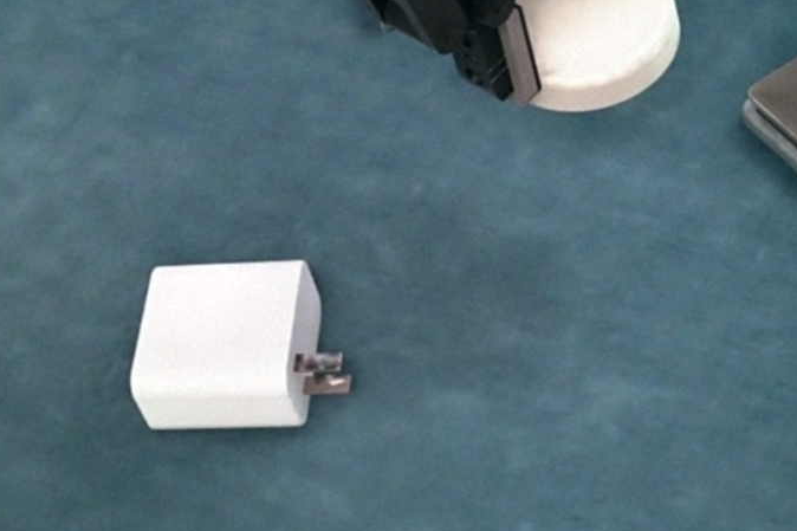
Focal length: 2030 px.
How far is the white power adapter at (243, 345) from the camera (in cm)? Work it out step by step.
Physical size: about 5.9 cm
Edge pixels: (136, 350), (316, 342)
Apparent size = sqrt((316 - 136)^2 + (350 - 342)^2) = 180 px
Distance from the camera = focal length * physical size / apparent size = 2030 * 5.9 / 180 = 66.5 cm
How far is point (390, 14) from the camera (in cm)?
53.4
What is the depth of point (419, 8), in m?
0.513
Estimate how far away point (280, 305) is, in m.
0.642
